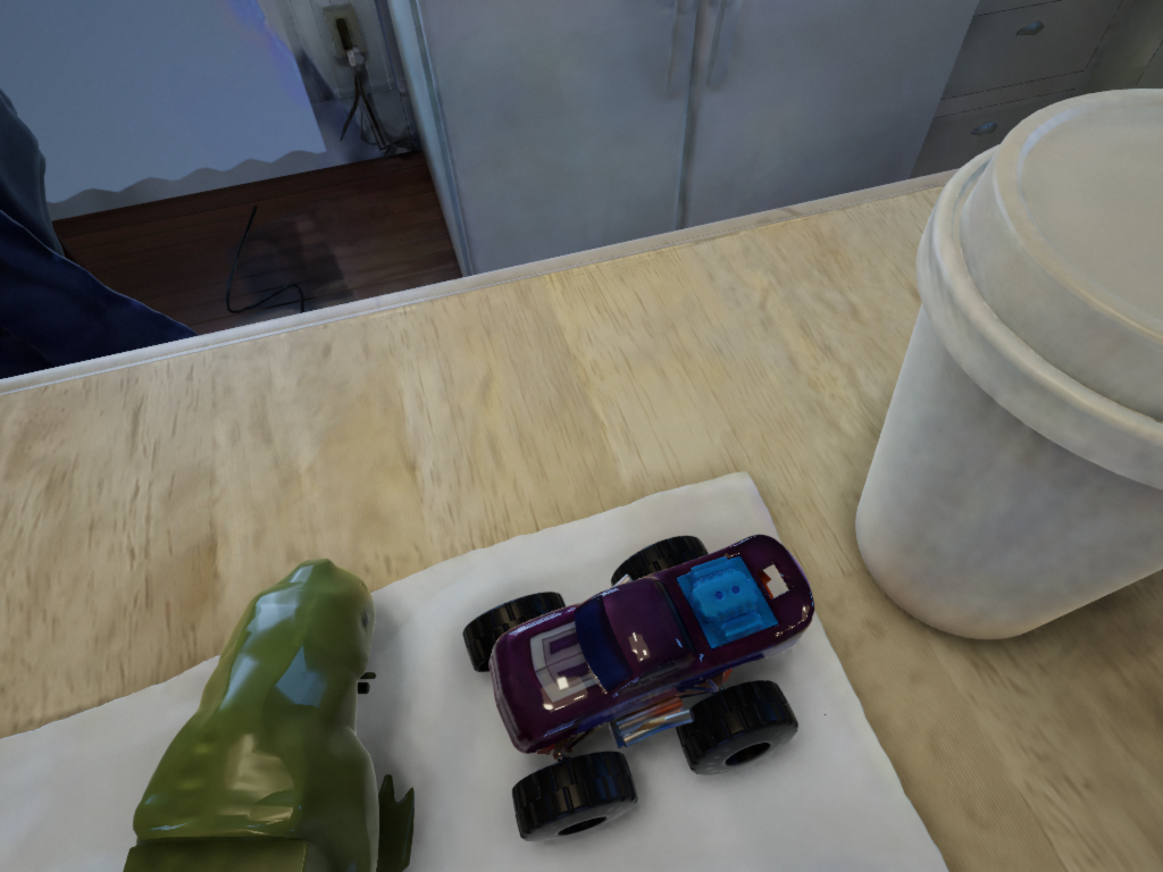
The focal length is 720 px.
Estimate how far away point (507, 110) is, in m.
1.12
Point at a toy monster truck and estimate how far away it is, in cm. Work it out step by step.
Pixel: (545, 665)
Edge pixels: (506, 732), (814, 609)
Apparent size = √((814 − 506)² + (732 − 609)²) = 332 px
Physical size ≈ 7.1 cm
Distance from the camera = focal length × physical size / apparent size = 720 × 7.1 / 332 = 15.4 cm
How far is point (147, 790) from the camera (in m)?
0.13
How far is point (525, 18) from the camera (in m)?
1.02
